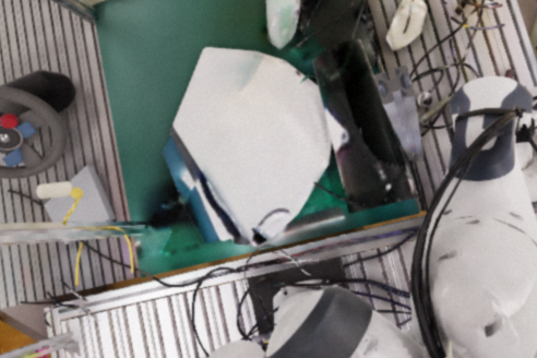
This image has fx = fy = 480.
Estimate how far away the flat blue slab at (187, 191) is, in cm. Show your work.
Actual size ≈ 26.1 cm
Endpoints: (166, 144), (211, 243)
Size in pixels = √((211 - 166)² + (243 - 144)²) = 109 px
Distance from the camera = focal length × actual size / size in pixels = 480 × 26.1 / 109 = 114.9 cm
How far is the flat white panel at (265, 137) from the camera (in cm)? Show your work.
Actual size ≈ 42.9 cm
Endpoints: (204, 48), (307, 198)
Size in pixels = √((307 - 204)² + (198 - 48)²) = 182 px
Distance from the camera = focal length × actual size / size in pixels = 480 × 42.9 / 182 = 113.1 cm
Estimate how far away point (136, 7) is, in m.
1.219
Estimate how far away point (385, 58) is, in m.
1.032
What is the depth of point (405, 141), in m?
0.703
